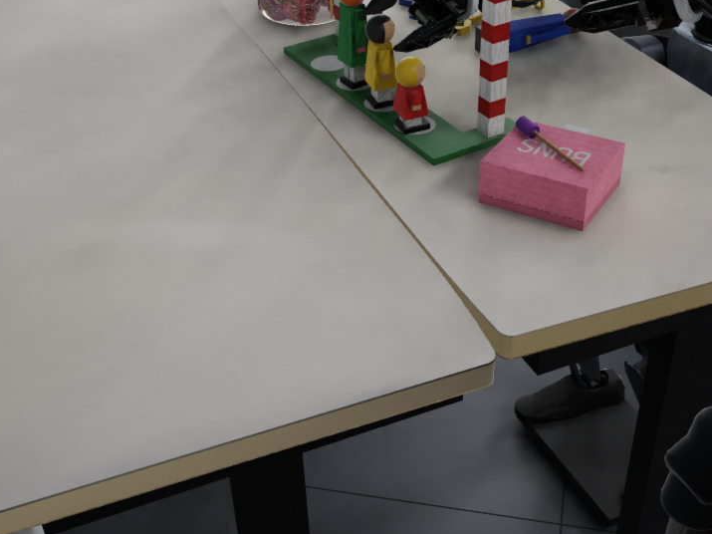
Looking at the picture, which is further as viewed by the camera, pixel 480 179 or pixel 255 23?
pixel 255 23

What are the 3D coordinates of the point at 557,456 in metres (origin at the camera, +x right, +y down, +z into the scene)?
(0.340, 0.321, 1.764)

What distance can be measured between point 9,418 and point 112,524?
1010 mm

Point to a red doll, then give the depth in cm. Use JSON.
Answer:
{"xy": [407, 95], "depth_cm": 106.8}

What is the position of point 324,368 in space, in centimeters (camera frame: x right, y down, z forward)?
(-2.5, 7.8, 80.6)

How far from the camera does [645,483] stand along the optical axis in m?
1.026

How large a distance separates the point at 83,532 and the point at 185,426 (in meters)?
1.053

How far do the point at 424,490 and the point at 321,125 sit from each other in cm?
83.5

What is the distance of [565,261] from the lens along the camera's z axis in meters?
0.911

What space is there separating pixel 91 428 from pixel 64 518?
0.067 metres

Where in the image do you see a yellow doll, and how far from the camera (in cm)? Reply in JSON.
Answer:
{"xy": [379, 76], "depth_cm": 111.9}

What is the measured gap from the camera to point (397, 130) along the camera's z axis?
3.612ft

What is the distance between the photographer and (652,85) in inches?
46.55

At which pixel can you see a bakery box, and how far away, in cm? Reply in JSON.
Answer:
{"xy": [538, 184], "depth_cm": 94.6}

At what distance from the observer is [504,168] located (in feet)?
3.140

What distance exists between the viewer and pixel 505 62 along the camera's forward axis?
3.414ft

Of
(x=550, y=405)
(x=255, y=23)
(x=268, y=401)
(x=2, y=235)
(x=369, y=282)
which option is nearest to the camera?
(x=268, y=401)

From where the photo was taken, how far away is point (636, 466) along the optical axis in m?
1.034

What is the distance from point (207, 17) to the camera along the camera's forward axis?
139.1 cm
